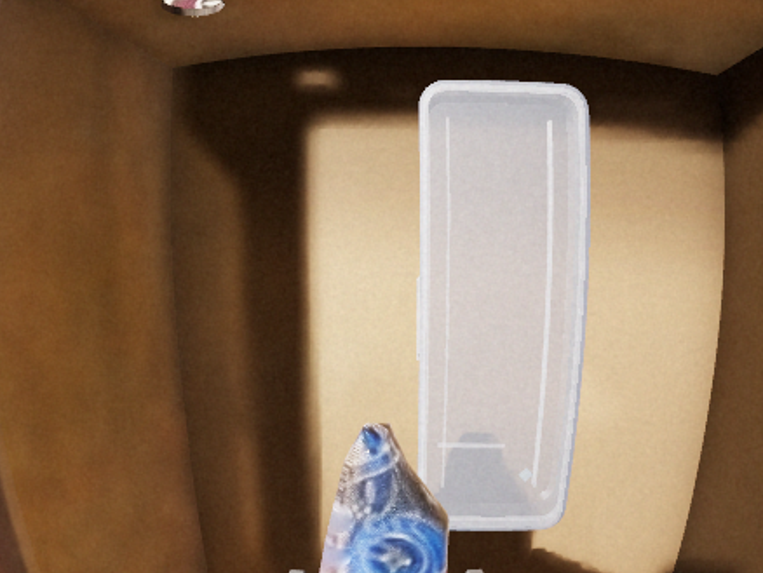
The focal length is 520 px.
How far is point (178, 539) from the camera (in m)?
0.180
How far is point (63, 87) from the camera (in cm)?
11.0
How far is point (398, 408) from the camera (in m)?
0.181
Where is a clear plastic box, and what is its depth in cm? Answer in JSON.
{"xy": [523, 401], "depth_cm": 15.0}
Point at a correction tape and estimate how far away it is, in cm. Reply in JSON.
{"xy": [370, 537], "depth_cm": 12.5}
